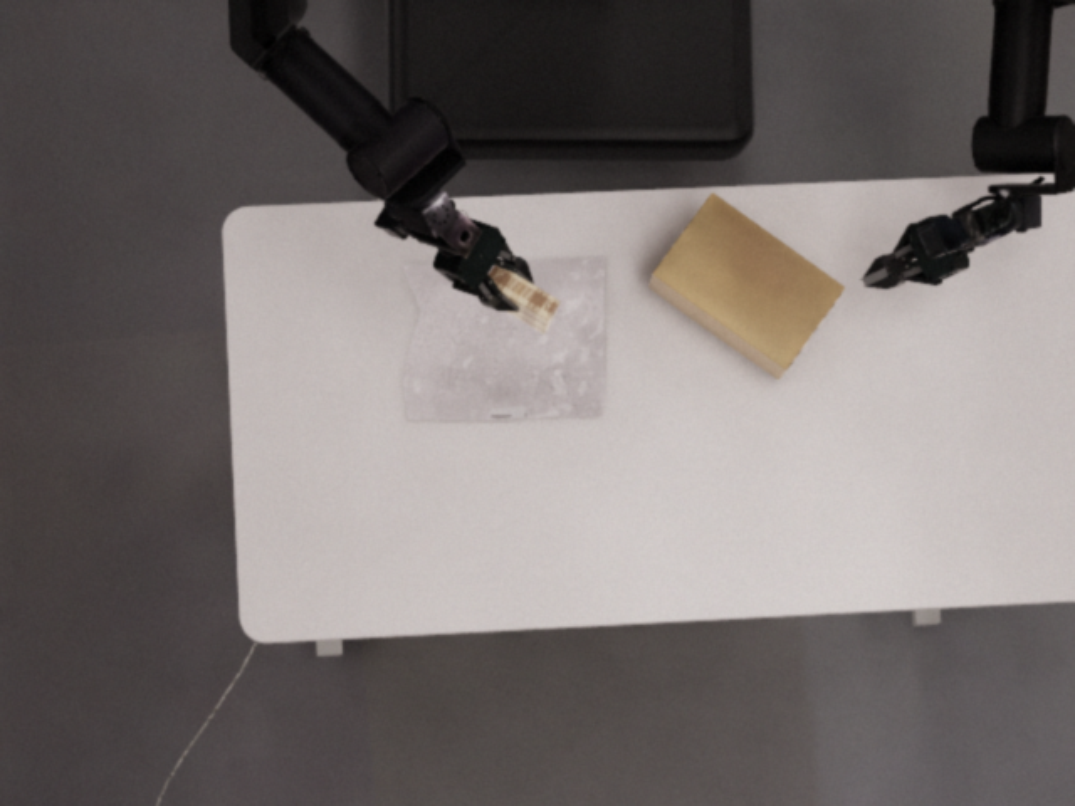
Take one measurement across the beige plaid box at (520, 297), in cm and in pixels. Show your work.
Actual span ≈ 9.2 cm
Endpoints: (493, 281), (553, 318)
Apparent span = √((553 - 493)² + (318 - 281)²) = 70 px
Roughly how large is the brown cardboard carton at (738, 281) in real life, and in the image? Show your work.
Actual span ≈ 22.3 cm
Endpoints: (678, 238), (812, 334)
Apparent span = √((812 - 678)² + (334 - 238)²) = 165 px
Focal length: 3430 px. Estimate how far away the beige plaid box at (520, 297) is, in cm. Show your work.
Depth = focal length · actual span / apparent span = 3430 · 9.2 / 70 = 450.8 cm
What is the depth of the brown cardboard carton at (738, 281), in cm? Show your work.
Depth = focal length · actual span / apparent span = 3430 · 22.3 / 165 = 463.6 cm
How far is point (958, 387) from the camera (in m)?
4.72
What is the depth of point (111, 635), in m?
5.37
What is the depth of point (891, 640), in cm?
545.9
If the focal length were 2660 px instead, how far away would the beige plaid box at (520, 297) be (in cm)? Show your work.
Depth = focal length · actual span / apparent span = 2660 · 9.2 / 70 = 349.6 cm
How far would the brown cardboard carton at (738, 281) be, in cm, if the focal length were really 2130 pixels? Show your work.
Depth = focal length · actual span / apparent span = 2130 · 22.3 / 165 = 287.9 cm
